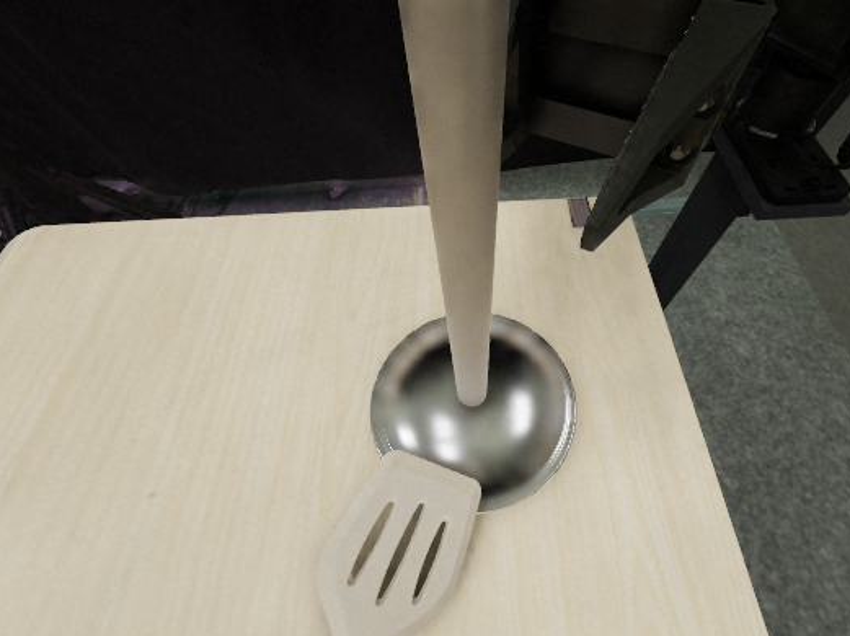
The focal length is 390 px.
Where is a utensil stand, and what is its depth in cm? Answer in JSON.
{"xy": [513, 429], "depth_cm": 25.7}
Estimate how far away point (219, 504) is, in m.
0.256
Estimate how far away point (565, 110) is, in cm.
17.7
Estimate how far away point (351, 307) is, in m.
0.328
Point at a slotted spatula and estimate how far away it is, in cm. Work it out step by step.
Position in the image: (379, 617)
Edge pixels: (331, 536), (454, 585)
Size in pixels = √((454 - 331)² + (585 - 536)²) = 132 px
Physical size ≈ 7.7 cm
Distance = focal length × physical size / size in pixels = 390 × 7.7 / 132 = 22.8 cm
